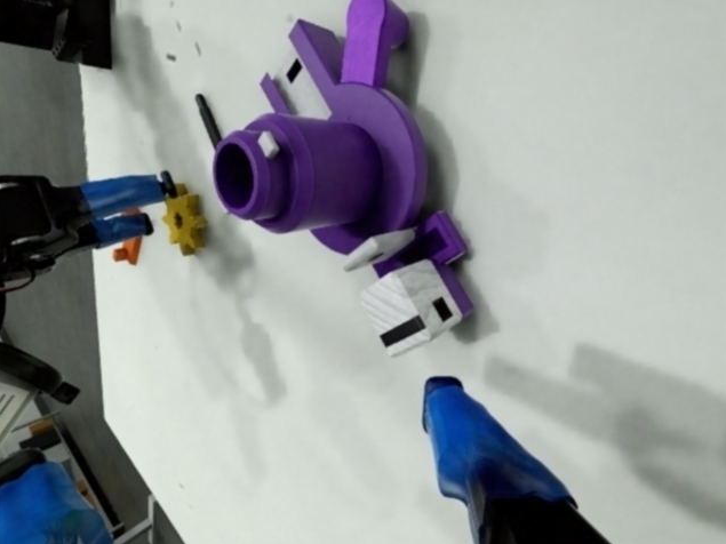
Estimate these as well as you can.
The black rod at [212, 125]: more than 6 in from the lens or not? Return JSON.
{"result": true}
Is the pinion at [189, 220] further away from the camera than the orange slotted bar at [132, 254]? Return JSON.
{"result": false}
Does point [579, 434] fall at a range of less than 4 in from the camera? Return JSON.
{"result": false}
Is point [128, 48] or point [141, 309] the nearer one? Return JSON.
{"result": "point [128, 48]"}
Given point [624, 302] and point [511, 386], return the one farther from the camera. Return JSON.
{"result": "point [511, 386]"}
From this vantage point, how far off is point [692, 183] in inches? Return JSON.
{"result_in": 5}
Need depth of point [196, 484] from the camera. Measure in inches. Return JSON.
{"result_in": 18}
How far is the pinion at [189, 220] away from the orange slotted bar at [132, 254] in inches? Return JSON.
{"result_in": 6}
